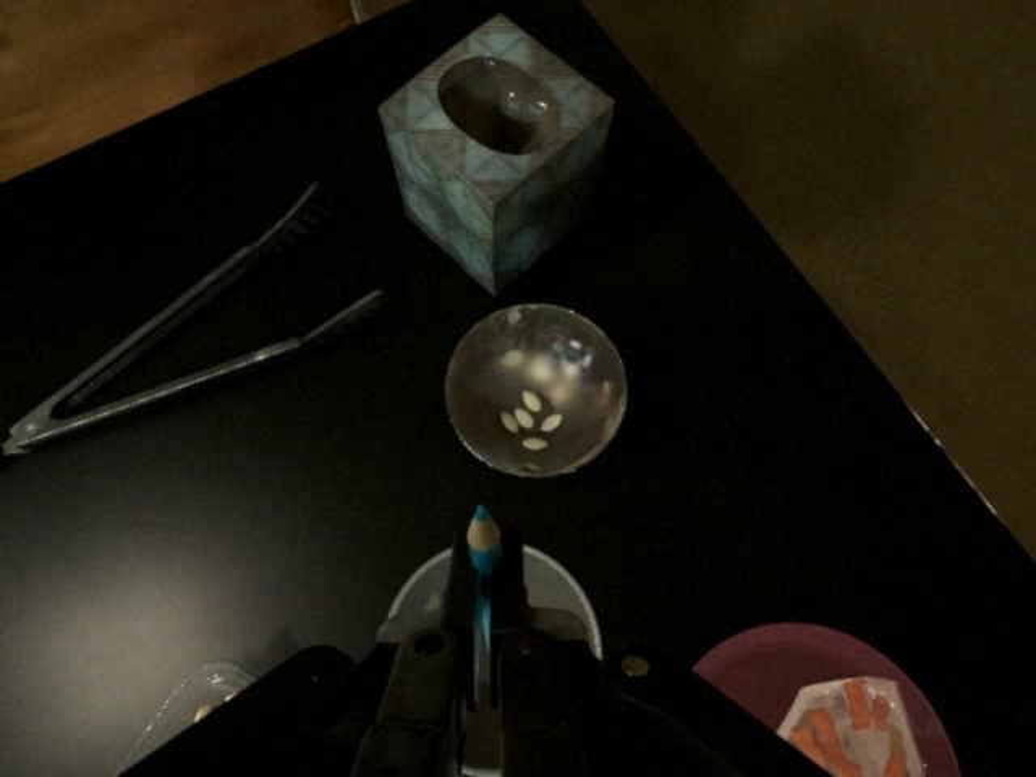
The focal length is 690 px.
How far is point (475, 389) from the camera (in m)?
0.505
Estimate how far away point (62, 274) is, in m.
0.559
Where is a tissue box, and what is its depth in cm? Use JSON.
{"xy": [494, 164], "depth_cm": 43.7}
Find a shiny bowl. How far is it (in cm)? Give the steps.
Location: (523, 360)
Edge pixels: (445, 391), (626, 391)
Size in the image = 626 - 445 = 181 px
Actual size: about 12.5 cm
Depth = focal length * actual size / size in the image = 690 * 12.5 / 181 = 47.7 cm
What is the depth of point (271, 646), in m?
0.469
